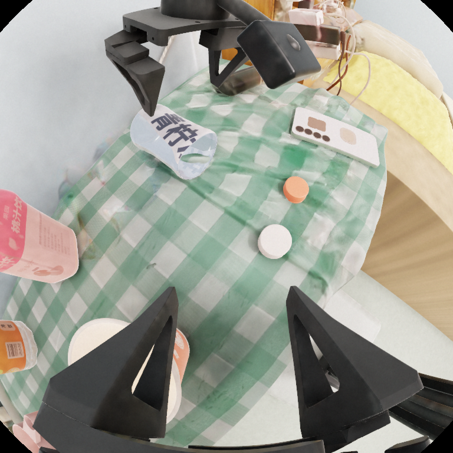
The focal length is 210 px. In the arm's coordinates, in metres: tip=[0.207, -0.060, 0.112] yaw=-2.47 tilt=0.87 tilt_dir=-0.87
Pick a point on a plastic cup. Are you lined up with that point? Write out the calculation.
Plastic cup: at (164, 130)
Going straight down, the gripper lands at: (232, 295)
Gap right in the picture ≈ -0.078 m
Gap up in the picture ≈ 0.180 m
Picture right, in the arm's axes = (cos(yaw), sin(yaw)) = (cos(-2.47), sin(-2.47)) = (-0.783, -0.622)
Picture up, in the arm's axes = (-sin(yaw), cos(yaw)) = (0.622, -0.783)
Move = gap right × picture right + gap up × picture up = -0.078 × (-0.783, -0.622) + 0.180 × (0.622, -0.783) = (0.173, -0.092) m
Goal = tip + move = (0.207, -0.060) + (0.173, -0.092) = (0.380, -0.152) m
Length of the move = √(0.173² + (-0.092)²) = 0.196 m
Lined up (within 0.02 m)? 0.196 ≥ 0.02, so no
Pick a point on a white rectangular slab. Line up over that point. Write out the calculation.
White rectangular slab: at (357, 144)
Going straight down, the gripper lands at: (232, 295)
Gap right in the picture ≈ 0.213 m
Gap up in the picture ≈ 0.223 m
Picture right, in the arm's axes = (cos(yaw), sin(yaw)) = (cos(-2.47), sin(-2.47)) = (-0.783, -0.622)
Picture up, in the arm's axes = (-sin(yaw), cos(yaw)) = (0.622, -0.783)
Move = gap right × picture right + gap up × picture up = 0.213 × (-0.783, -0.622) + 0.223 × (0.622, -0.783) = (-0.028, -0.307) m
Goal = tip + move = (0.207, -0.060) + (-0.028, -0.307) = (0.179, -0.367) m
Length of the move = √((-0.028)² + (-0.307)²) = 0.308 m
Lined up before moving (within 0.02 m)? 0.308 ≥ 0.02, so no
